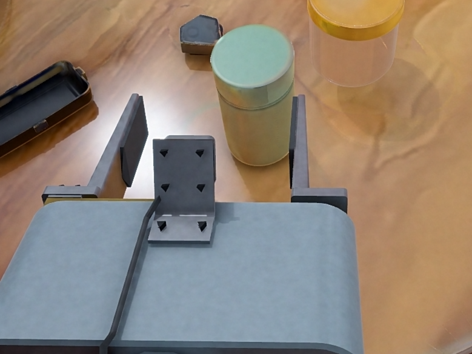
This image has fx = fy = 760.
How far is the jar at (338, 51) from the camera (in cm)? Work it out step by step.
Physical size ~ 7.9 cm
Edges: (309, 49), (393, 56)
Size in pixels = sqrt((393 - 309)**2 + (56 - 49)**2) = 84 px
Distance from the camera = focal length * physical size / size in pixels = 760 * 7.9 / 84 = 71.5 cm
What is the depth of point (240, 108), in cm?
59.8
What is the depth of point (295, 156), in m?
0.40
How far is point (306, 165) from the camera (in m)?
0.39
